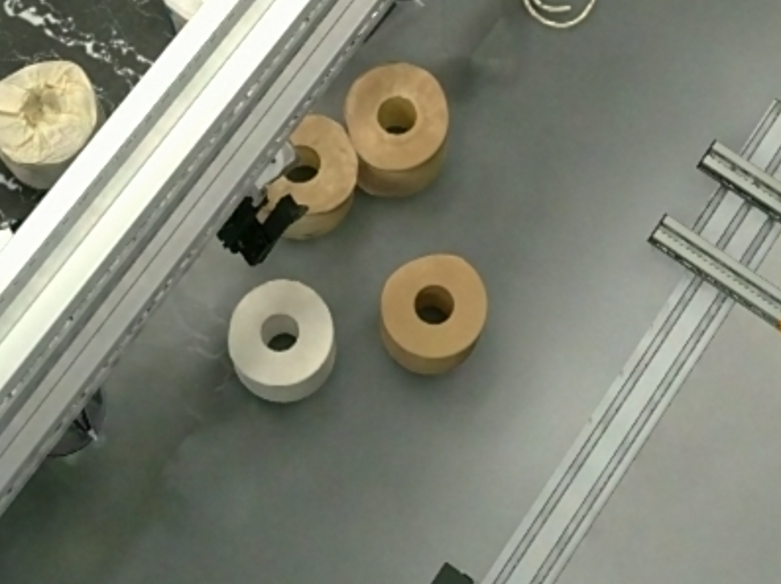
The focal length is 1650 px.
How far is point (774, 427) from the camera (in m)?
2.442
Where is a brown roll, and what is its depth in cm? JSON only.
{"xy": [465, 321], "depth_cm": 161.2}
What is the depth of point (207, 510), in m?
1.643
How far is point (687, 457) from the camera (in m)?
2.424
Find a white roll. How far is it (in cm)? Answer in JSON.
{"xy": [248, 354], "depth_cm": 159.5}
